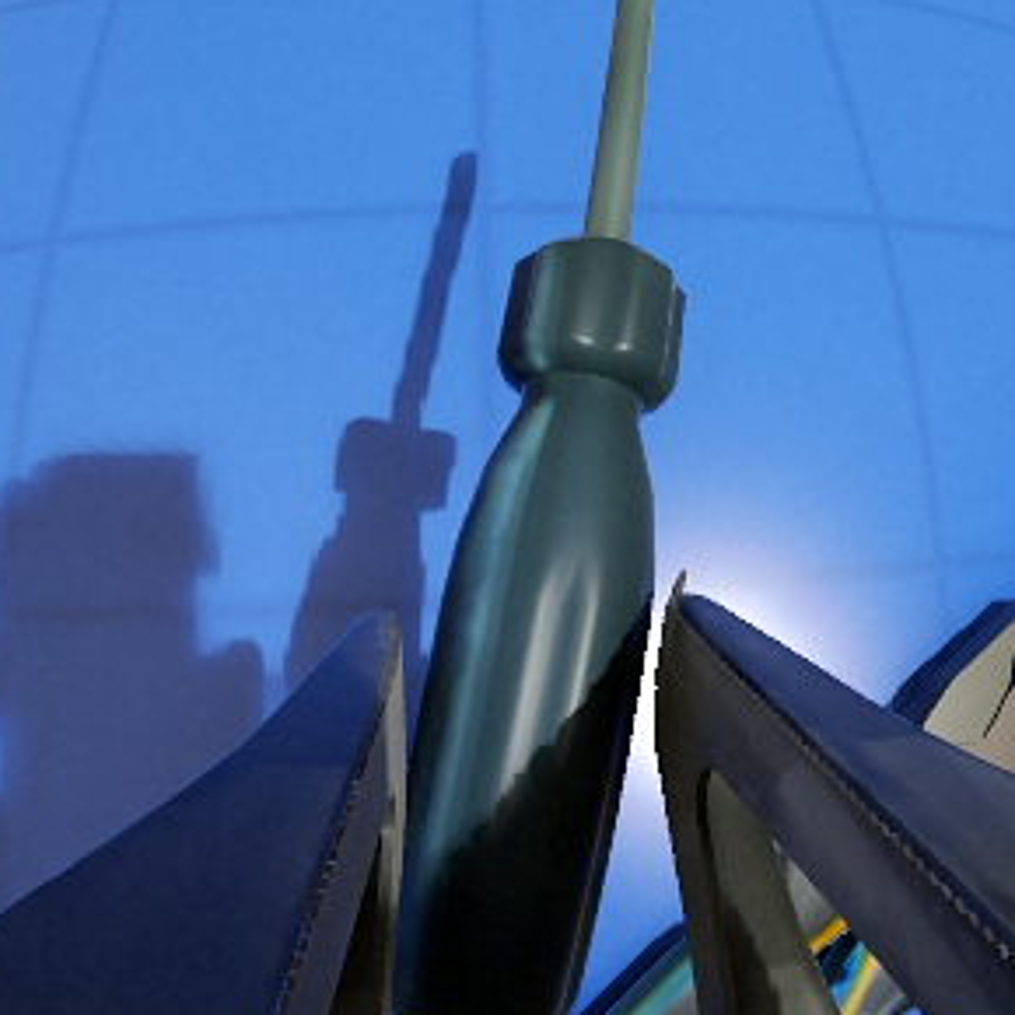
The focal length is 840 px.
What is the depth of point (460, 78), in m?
0.195
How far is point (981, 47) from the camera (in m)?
0.212
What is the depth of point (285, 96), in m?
0.192
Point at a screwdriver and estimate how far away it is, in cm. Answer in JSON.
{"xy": [488, 799], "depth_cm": 7.6}
